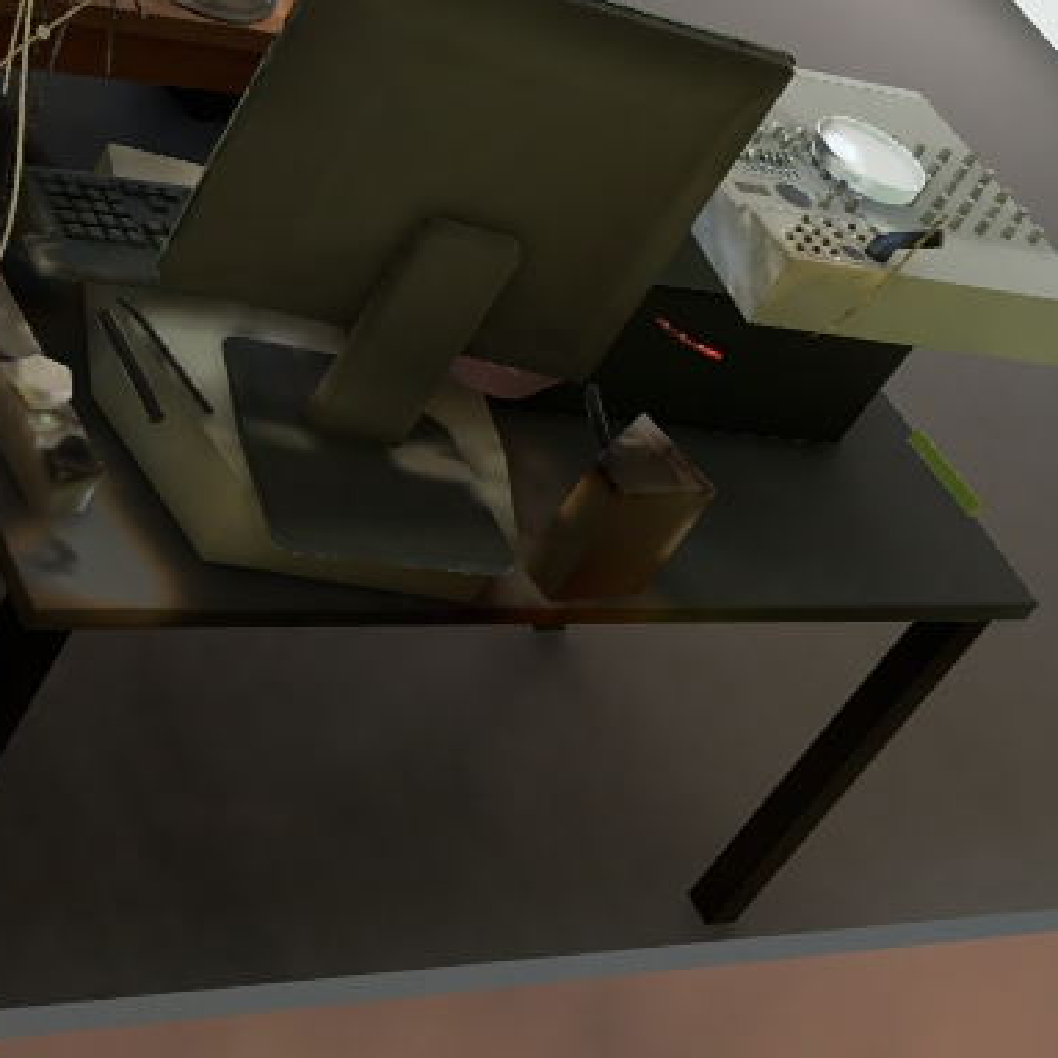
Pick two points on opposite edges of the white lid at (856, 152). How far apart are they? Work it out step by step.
True span ≈ 11.0 cm
Edges: (815, 125), (916, 193)
Span in the image = √((916 - 815)² + (193 - 125)²) = 122 px
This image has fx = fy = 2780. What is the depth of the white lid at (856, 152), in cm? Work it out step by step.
Depth = focal length · true span / span in the image = 2780 · 11.0 / 122 = 250.7 cm
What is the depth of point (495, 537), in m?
2.288
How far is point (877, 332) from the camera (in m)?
2.451
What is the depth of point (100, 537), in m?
2.235
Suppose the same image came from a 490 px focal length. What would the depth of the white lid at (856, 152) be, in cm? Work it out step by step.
Depth = focal length · true span / span in the image = 490 · 11.0 / 122 = 44.2 cm
